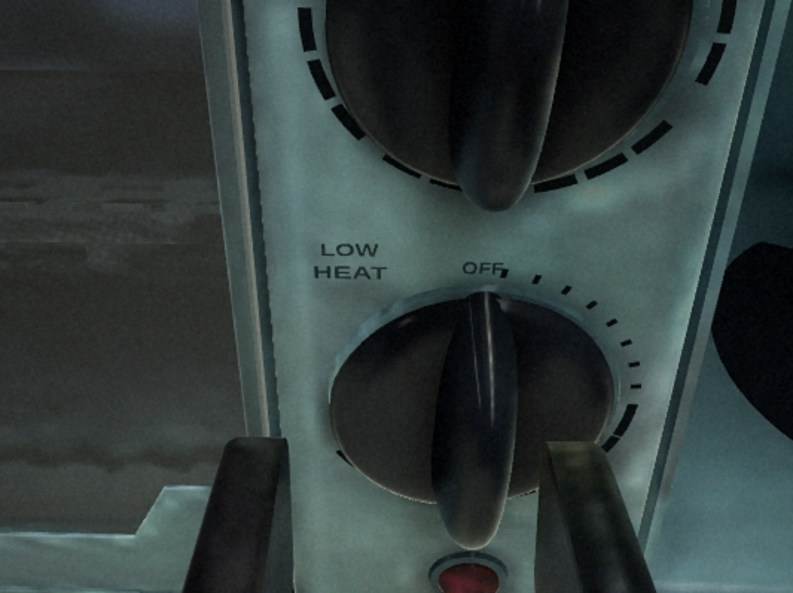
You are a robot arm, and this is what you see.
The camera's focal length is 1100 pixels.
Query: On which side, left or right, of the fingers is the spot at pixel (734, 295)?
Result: right
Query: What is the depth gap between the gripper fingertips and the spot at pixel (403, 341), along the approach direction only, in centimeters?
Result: 1.5 centimeters
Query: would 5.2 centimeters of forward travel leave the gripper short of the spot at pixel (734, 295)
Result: yes
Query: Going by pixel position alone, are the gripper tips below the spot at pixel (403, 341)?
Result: yes
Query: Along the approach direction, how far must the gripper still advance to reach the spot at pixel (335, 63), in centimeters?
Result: 0.5 centimeters
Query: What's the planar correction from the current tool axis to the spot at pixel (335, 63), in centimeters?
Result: 0.8 centimeters left, 5.1 centimeters up
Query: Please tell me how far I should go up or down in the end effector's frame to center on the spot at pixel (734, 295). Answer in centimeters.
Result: 1.9 centimeters down
